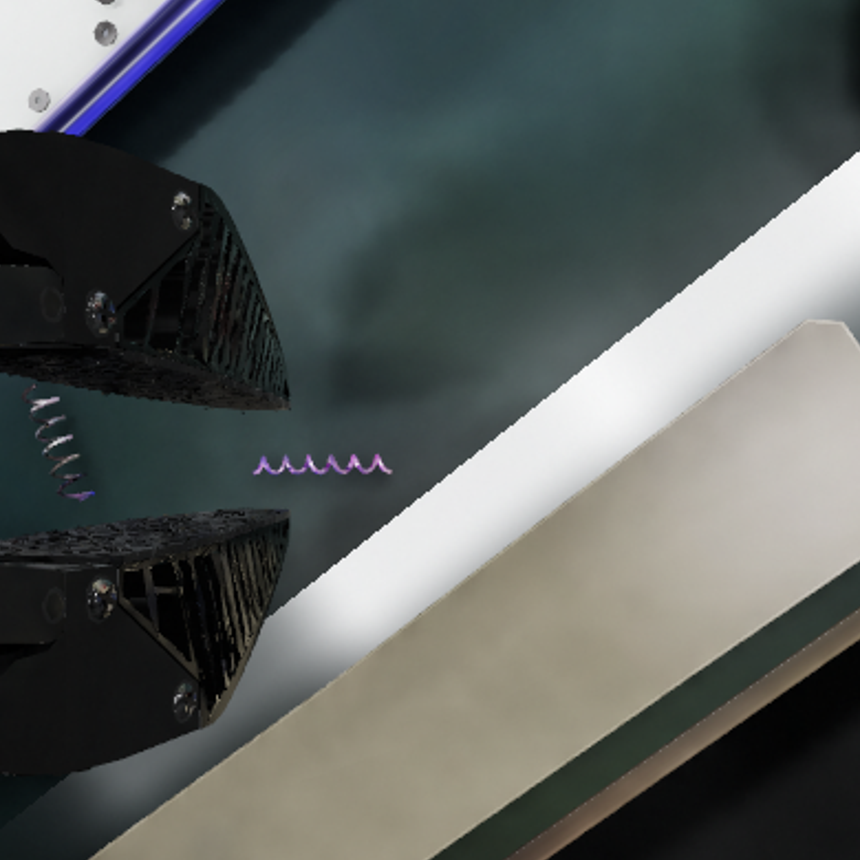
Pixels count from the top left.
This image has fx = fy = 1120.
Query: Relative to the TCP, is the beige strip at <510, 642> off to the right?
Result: Yes.
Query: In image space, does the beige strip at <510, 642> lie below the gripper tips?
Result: Yes.
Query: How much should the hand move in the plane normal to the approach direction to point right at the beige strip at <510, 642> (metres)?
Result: Go 0.041 metres to the right and 0.035 metres down.
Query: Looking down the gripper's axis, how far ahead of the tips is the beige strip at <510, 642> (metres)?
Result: About 0.017 metres along the axis.
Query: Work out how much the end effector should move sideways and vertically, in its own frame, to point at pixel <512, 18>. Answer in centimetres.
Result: The alignment correction needed for pixel <512, 18> in the tool frame is 4.1 centimetres to the right and 8.6 centimetres up.
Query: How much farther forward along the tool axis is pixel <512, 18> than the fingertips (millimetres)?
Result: Roughly 23 millimetres ahead of the tips.
